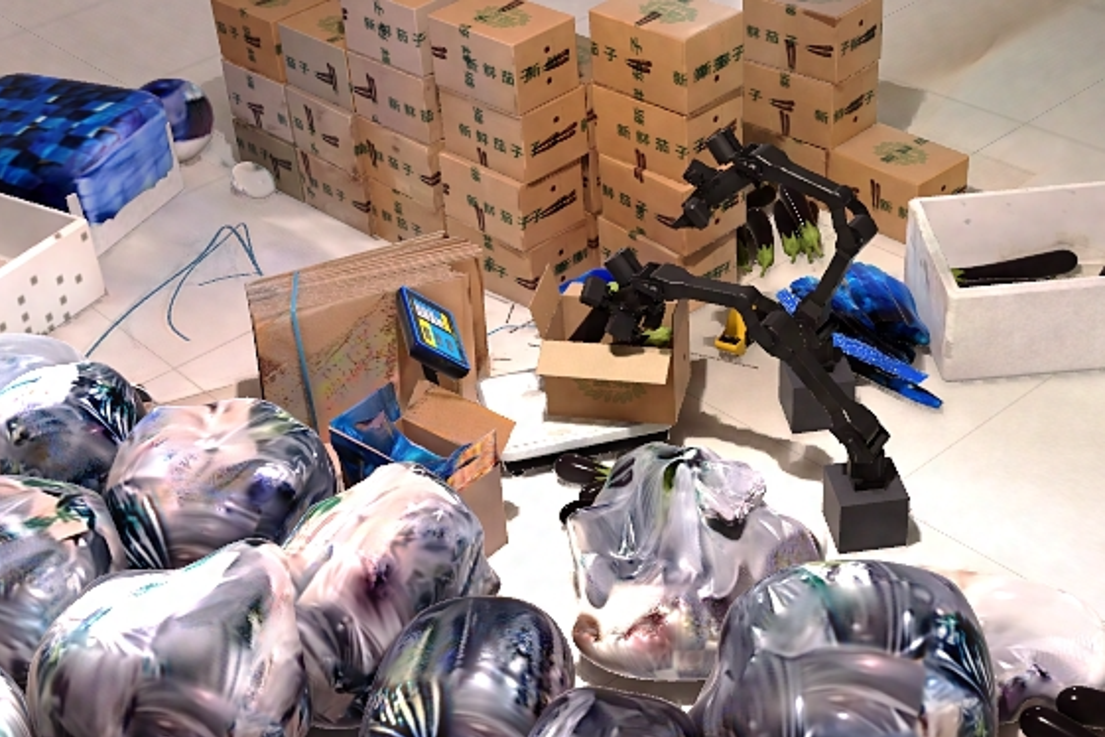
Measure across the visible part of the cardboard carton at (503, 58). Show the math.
Physical span ≈ 35.4 cm
Edge pixels: (433, 58), (576, 58)
Span in the image = 576 - 433 = 143 px
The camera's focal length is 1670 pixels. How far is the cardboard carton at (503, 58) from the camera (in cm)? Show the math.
Distance = focal length · physical span / span in the image = 1670 · 35.4 / 143 = 413.4 cm
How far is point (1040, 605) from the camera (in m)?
3.14
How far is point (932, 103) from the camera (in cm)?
494.8
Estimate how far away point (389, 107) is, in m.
4.31
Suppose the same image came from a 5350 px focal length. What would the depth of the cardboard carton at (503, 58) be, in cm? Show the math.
Distance = focal length · physical span / span in the image = 5350 · 35.4 / 143 = 1324.4 cm
